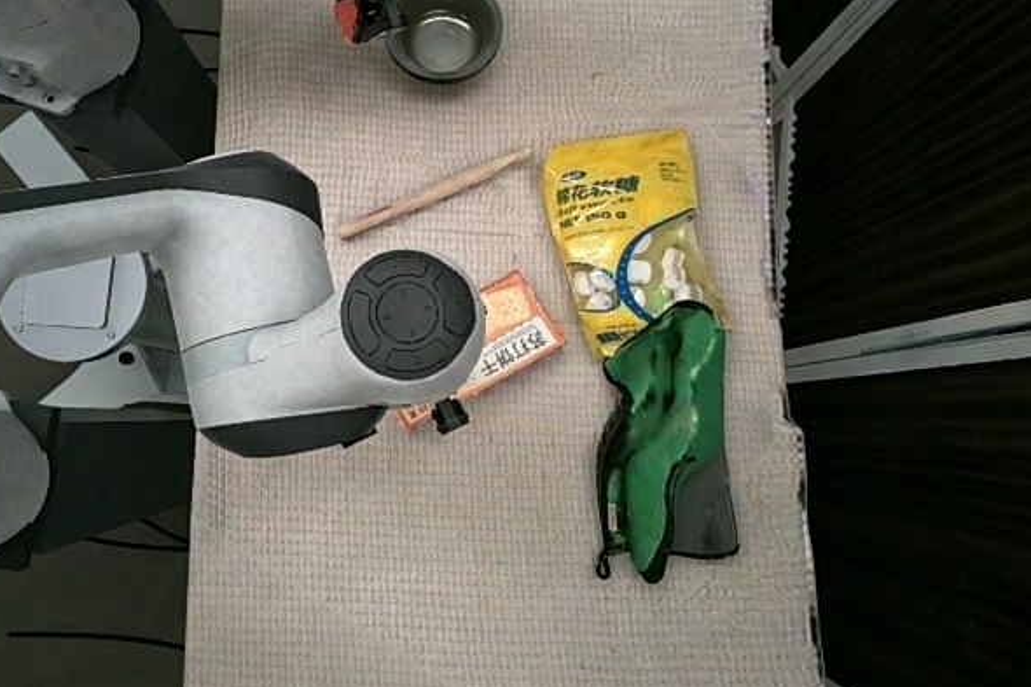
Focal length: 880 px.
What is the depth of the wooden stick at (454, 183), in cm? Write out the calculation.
Real size ≈ 23.6 cm
Edges: (339, 235), (531, 150)
Size in the image = √((531 - 339)² + (235 - 150)²) = 210 px
Distance = focal length × real size / size in the image = 880 × 23.6 / 210 = 98.9 cm
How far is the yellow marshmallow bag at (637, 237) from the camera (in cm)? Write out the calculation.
Real size ≈ 15.5 cm
Edges: (559, 257), (698, 223)
Size in the image = √((698 - 559)² + (257 - 223)²) = 143 px
Distance = focal length × real size / size in the image = 880 × 15.5 / 143 = 95.4 cm
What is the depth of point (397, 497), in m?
0.951
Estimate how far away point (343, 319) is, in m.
0.450
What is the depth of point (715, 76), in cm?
103.0
